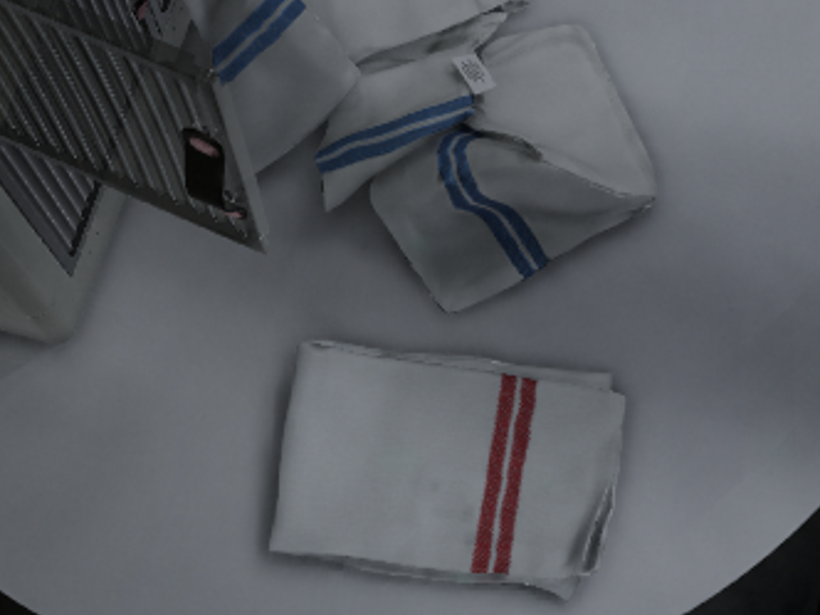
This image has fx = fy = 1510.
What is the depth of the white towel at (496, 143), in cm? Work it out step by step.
Real size ~ 21.1 cm
Edge pixels: (370, 204), (614, 87)
Size in pixels = sqrt((614 - 370)**2 + (204 - 87)**2) = 271 px
Depth = focal length * real size / size in pixels = 1510 * 21.1 / 271 = 117.6 cm
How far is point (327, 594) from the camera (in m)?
1.033
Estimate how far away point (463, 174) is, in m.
1.049
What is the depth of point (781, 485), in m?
1.068
